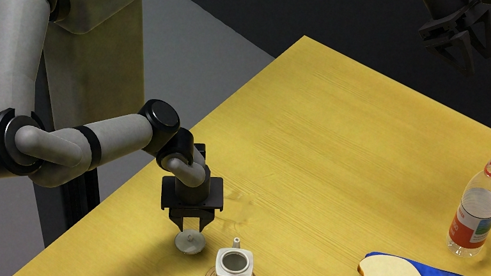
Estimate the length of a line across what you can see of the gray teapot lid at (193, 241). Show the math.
Actual size ~ 5.5 cm
Opposite edges: (174, 241), (205, 241)
Apparent size = 205 - 174 = 31 px
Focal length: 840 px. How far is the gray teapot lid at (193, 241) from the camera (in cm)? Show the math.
Depth = focal length * actual size / apparent size = 840 * 5.5 / 31 = 149.0 cm
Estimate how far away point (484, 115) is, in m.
2.325
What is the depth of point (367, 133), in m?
1.663
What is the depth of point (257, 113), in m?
1.708
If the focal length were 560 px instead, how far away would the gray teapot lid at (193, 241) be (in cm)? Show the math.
Depth = focal length * actual size / apparent size = 560 * 5.5 / 31 = 99.4 cm
